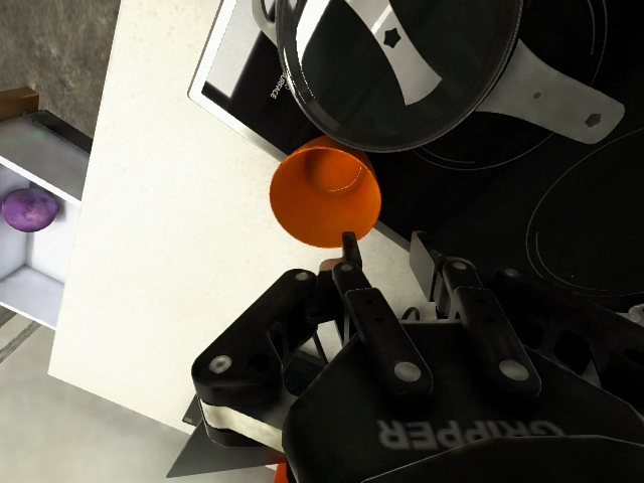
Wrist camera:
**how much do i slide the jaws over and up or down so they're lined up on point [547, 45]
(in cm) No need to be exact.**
Right: 12 cm, then up: 11 cm

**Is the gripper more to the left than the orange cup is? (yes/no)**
No

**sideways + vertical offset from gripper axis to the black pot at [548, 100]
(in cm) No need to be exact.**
Right: 9 cm, then up: 7 cm

